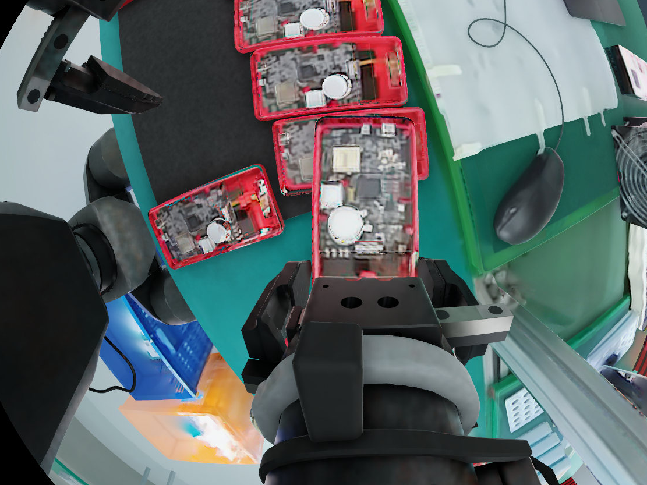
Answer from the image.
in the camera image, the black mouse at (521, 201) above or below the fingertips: above
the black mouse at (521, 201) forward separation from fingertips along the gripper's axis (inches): 2.4
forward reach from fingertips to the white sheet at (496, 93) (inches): 3.3
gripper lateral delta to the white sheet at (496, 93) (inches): right 4.8
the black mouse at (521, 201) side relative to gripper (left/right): right
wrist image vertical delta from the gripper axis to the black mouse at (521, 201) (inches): up 1.1
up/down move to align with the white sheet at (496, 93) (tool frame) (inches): up 4.9
